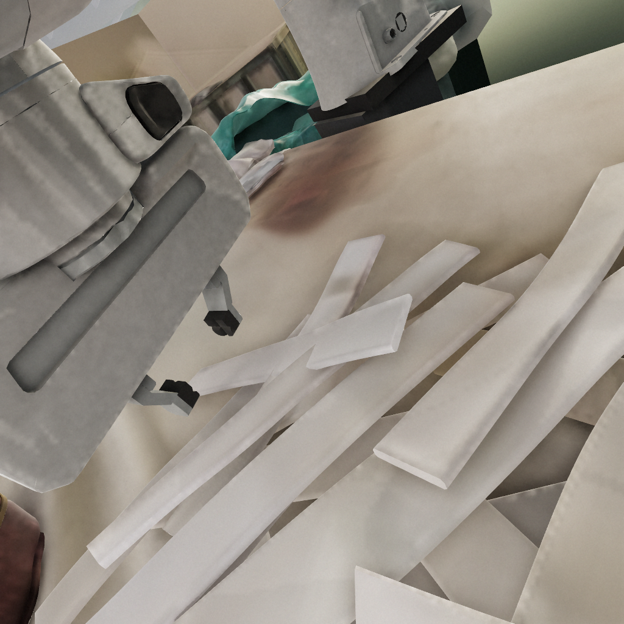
Question: What's the z-distance of the white strip near (255, 366) from the camera?
Answer: Around 8.8 inches

Question: closest to cam between the surface at (16, 562) and the surface at (477, 458)?
Answer: The surface at (477, 458)

Question: So how far away from us is the surface at (287, 116) in this picture?
Answer: Around 51.6 inches

Question: For this image, determine the depth of the surface at (594, 537).
Answer: Around 3.0 inches

Question: Please tell me the depth of the surface at (185, 212) as seen from the camera.
Answer: Around 8.7 inches

